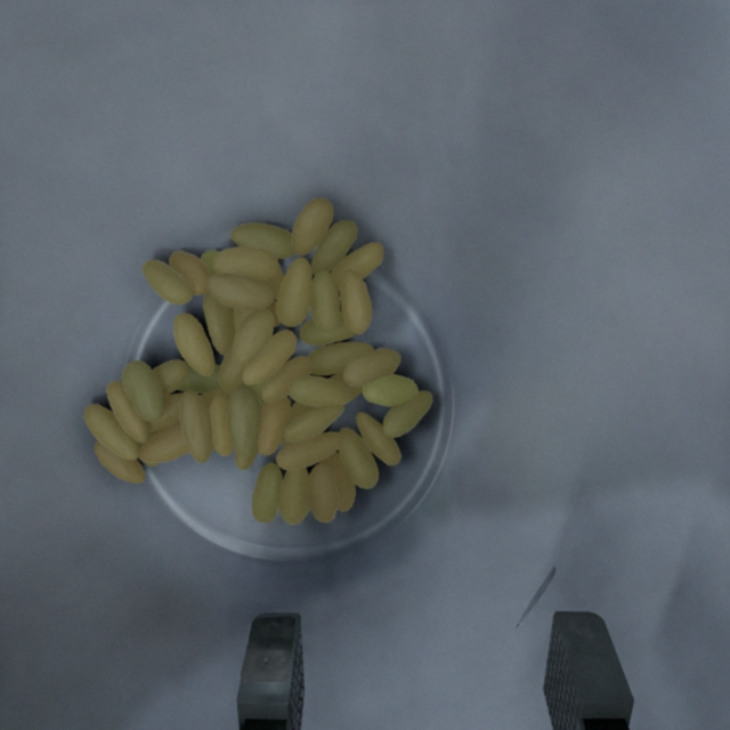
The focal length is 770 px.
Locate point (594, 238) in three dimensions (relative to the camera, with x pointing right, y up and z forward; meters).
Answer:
(0.050, 0.027, 0.168)

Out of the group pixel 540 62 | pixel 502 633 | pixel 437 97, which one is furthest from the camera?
pixel 502 633

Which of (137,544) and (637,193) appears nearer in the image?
(637,193)

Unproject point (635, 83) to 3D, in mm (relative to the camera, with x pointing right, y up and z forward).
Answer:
(42, 44, 120)

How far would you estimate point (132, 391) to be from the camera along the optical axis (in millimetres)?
207

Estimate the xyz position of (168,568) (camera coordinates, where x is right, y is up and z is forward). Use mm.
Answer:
(-58, -60, 225)

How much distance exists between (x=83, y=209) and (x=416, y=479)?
0.12 m

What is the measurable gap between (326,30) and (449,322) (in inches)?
3.62

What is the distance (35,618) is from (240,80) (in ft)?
0.47

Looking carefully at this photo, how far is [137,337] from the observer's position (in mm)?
225

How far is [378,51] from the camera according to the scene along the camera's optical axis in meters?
0.16

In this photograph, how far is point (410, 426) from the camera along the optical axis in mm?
220

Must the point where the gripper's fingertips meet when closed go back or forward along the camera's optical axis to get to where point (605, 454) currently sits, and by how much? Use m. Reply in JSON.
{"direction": "forward", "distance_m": 0.060}

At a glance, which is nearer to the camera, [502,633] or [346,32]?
[346,32]

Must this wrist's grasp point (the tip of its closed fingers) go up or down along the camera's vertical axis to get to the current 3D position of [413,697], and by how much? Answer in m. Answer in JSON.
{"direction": "down", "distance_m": 0.037}

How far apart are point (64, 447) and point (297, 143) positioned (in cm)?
10.6

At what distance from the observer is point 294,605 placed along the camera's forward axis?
0.23 metres

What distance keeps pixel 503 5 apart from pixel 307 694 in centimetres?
17.3

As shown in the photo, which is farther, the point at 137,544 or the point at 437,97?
the point at 137,544

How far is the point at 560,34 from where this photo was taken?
0.12m

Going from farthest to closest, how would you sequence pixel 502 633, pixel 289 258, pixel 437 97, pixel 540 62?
1. pixel 289 258
2. pixel 502 633
3. pixel 437 97
4. pixel 540 62

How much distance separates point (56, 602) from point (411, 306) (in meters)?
0.12

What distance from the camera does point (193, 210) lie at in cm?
20.8

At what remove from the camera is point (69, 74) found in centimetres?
15.8

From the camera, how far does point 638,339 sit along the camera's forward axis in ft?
0.56

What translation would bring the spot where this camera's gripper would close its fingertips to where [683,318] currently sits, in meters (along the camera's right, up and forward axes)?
(0.054, 0.059, 0.027)

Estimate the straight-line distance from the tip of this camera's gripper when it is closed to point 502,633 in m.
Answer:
0.08
